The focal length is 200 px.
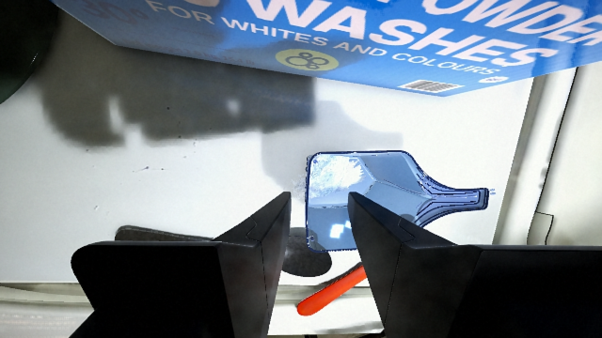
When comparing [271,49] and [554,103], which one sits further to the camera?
[554,103]

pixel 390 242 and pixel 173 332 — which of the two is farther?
pixel 390 242

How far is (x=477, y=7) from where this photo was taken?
71 millimetres

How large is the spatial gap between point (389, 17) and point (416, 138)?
146mm

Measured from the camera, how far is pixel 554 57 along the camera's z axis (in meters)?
0.103

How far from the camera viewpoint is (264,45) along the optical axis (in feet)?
0.402

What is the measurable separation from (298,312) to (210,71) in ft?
0.813

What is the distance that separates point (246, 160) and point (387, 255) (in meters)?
0.139

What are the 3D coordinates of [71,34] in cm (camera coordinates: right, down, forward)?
(-16.5, -9.7, 14.6)

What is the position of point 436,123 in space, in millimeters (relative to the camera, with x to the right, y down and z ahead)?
(136, -46, 203)

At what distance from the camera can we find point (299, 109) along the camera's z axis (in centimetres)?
17.9

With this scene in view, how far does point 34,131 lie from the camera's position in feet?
0.492

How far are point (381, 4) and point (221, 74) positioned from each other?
13.2 centimetres

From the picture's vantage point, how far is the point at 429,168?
20.9 centimetres

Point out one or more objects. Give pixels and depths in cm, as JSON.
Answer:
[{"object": "orange spoon", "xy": [318, 300], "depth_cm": 21.2}]

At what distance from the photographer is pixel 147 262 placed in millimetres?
37

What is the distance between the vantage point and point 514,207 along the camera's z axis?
0.233 meters

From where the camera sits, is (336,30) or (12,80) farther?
(12,80)
